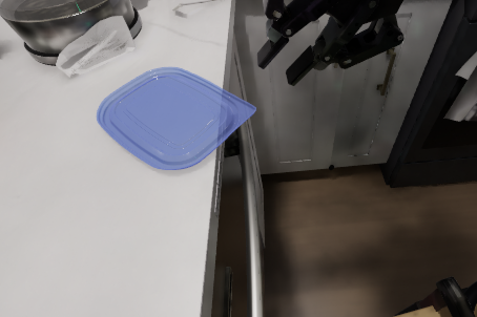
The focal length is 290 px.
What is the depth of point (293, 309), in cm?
97.8
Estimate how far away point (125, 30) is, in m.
0.409
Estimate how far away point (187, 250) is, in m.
0.230
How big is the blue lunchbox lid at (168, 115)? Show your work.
Real span ≈ 12.2 cm
Opposite edges: (131, 153), (205, 79)
Span in the image = √((205 − 131)² + (153 − 79)²) = 105 px
